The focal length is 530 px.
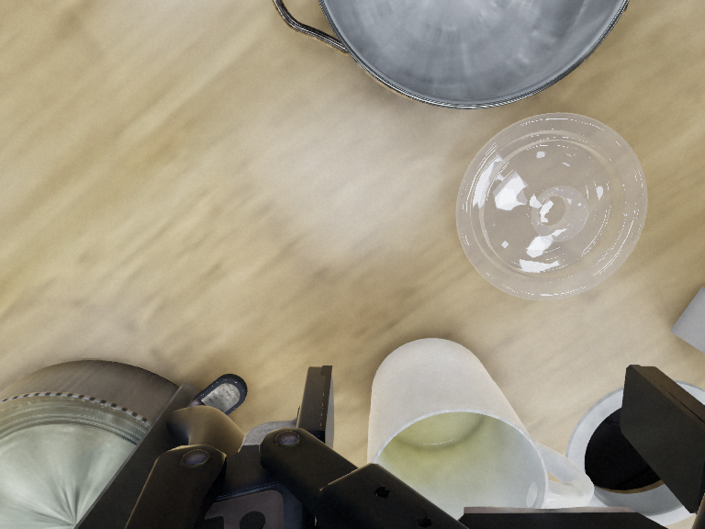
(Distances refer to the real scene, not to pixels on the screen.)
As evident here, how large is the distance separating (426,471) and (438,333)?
0.07m

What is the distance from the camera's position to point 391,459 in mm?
266

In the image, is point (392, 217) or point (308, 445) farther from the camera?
point (392, 217)

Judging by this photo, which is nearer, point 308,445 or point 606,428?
point 308,445

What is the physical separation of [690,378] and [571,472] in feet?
0.34

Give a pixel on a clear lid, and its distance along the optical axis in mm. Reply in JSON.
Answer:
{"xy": [585, 187], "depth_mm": 253}

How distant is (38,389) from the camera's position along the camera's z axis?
25.2 cm

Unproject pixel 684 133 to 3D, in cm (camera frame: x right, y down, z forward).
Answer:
(16.1, -6.3, 25.4)

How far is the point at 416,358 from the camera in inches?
10.03

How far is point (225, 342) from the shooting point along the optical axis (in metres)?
0.28

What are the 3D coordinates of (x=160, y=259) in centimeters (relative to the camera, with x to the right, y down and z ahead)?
(-10.0, -0.3, 27.3)

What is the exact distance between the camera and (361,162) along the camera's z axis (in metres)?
0.26

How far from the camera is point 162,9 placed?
0.24m

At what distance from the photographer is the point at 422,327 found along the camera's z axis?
0.28m

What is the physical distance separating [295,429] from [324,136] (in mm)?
173

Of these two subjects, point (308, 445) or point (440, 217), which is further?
point (440, 217)

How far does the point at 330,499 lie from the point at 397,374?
16.2 centimetres

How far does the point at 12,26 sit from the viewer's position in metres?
0.25
